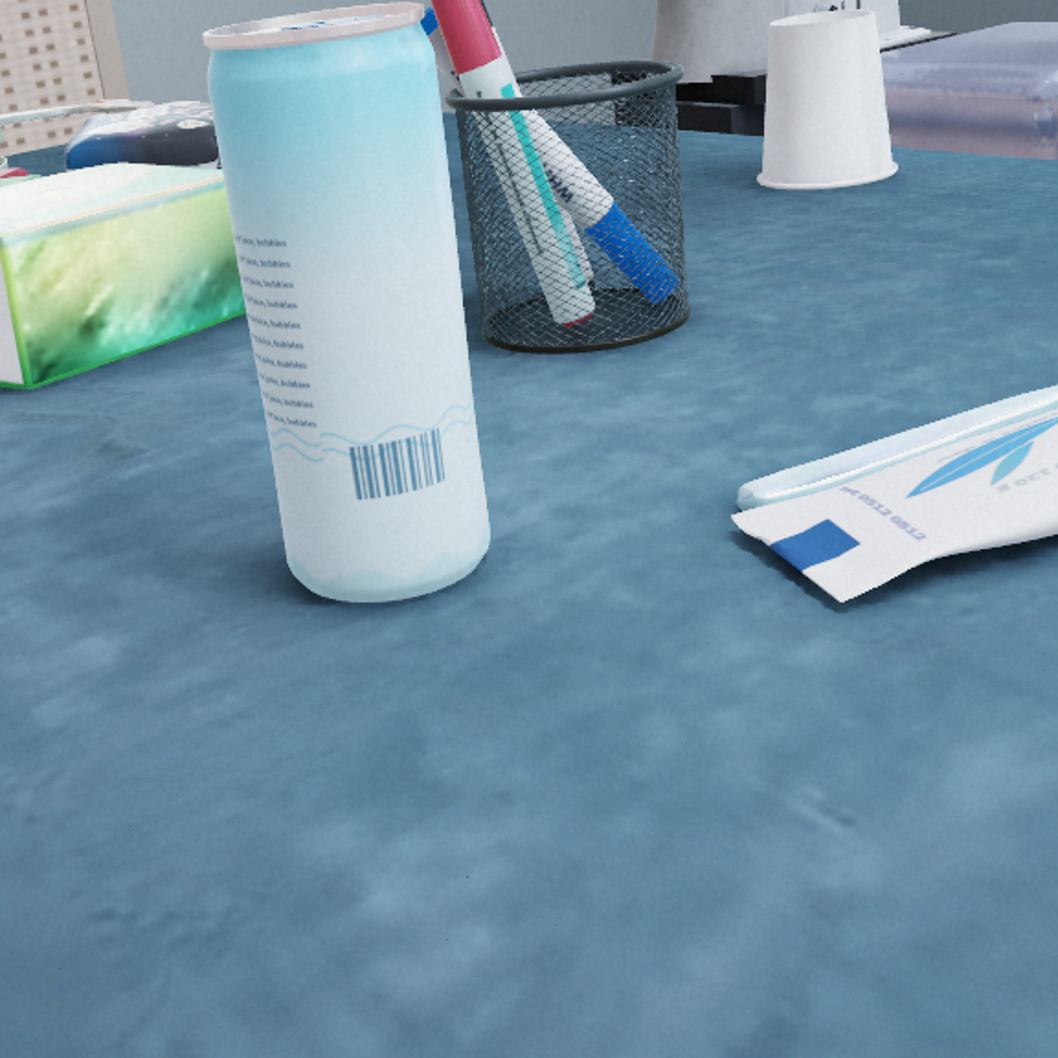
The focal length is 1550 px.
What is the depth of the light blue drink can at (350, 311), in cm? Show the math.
True span ≈ 14.3 cm
Opposite edges: (313, 11), (387, 600)
Span in the image = √((387 - 313)² + (600 - 11)²) = 594 px
Distance from the camera = focal length × true span / span in the image = 1550 × 14.3 / 594 = 37.3 cm
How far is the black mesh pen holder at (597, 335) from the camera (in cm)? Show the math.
True span ≈ 8.1 cm
Opposite edges: (468, 220), (681, 197)
Span in the image = √((681 - 468)² + (220 - 197)²) = 214 px
Distance from the camera = focal length × true span / span in the image = 1550 × 8.1 / 214 = 58.7 cm
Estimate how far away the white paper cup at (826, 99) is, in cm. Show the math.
True span ≈ 5.9 cm
Opposite edges: (766, 106), (883, 93)
Span in the image = √((883 - 766)² + (106 - 93)²) = 118 px
Distance from the camera = focal length × true span / span in the image = 1550 × 5.9 / 118 = 77.5 cm
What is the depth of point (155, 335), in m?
0.669
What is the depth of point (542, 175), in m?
0.580
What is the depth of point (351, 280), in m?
0.364
